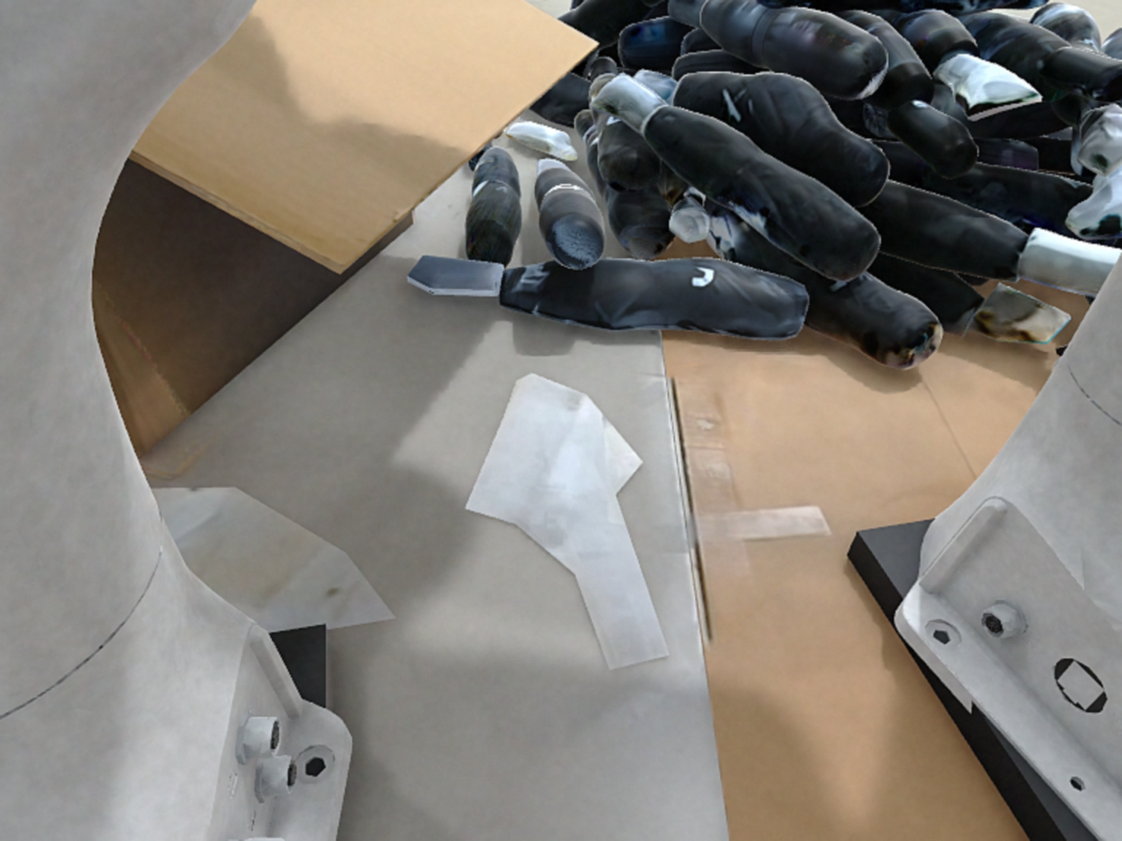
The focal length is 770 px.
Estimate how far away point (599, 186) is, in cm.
77.9
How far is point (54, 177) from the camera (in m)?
0.14
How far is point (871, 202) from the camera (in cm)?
60.3
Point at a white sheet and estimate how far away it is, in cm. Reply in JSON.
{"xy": [538, 453], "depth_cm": 50.4}
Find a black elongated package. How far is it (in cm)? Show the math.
Pixel: (738, 288)
Opposite edges: (407, 279), (809, 303)
Size in the image = √((809 - 407)² + (303 - 279)²) = 403 px
True size ≈ 32.3 cm
Distance = focal length · true size / size in the image = 770 · 32.3 / 403 = 61.7 cm
